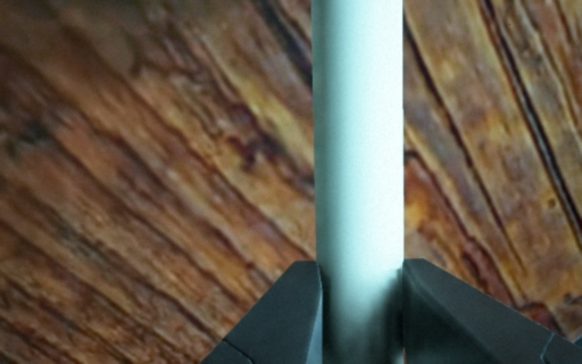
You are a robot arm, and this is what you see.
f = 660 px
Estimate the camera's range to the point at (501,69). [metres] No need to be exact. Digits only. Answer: 0.35
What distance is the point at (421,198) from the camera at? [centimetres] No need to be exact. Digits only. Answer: 37
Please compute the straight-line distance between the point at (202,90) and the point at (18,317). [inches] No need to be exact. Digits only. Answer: 6
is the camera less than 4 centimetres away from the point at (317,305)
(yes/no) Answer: no
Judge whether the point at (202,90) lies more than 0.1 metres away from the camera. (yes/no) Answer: yes
